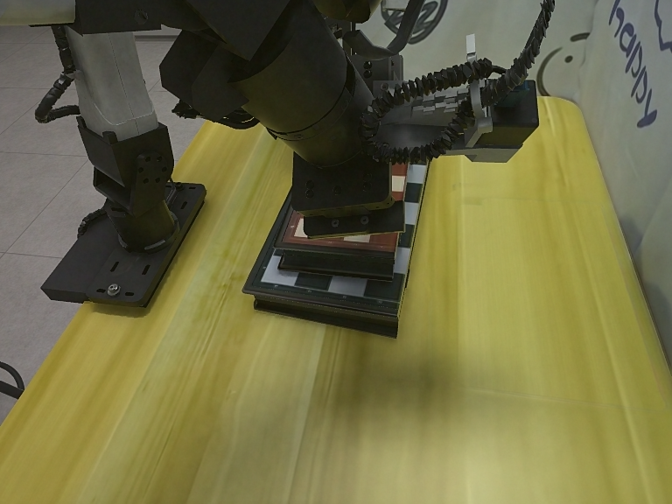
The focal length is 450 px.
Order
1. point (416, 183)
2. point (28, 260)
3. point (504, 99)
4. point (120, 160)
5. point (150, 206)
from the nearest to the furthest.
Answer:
point (504, 99), point (120, 160), point (150, 206), point (416, 183), point (28, 260)

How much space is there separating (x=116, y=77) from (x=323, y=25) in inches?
11.84

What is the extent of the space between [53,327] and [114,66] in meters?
1.291

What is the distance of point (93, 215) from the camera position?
0.584 metres

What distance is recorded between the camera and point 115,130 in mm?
432

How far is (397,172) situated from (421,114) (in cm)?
26.1

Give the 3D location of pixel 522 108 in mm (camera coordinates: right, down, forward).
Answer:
(102, -78, 245)

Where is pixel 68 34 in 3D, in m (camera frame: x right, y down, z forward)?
(-0.229, -0.187, 0.387)

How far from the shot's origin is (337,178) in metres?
0.278

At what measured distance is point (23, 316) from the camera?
146.4 centimetres

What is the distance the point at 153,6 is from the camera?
13.8 centimetres

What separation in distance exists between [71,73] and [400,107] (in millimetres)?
314

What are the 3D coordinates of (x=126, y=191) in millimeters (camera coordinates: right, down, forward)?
(-232, -67, 499)

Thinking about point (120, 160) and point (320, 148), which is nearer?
point (320, 148)

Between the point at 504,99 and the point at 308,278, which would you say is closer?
the point at 504,99

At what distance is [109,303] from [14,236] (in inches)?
62.42

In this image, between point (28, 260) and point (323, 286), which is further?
point (28, 260)

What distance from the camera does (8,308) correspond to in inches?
58.72

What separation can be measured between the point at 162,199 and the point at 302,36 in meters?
0.359

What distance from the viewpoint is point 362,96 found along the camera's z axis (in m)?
0.242

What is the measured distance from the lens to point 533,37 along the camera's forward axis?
0.206m

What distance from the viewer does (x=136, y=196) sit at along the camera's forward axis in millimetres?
468

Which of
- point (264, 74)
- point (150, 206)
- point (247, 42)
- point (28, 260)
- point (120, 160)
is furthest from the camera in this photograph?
point (28, 260)
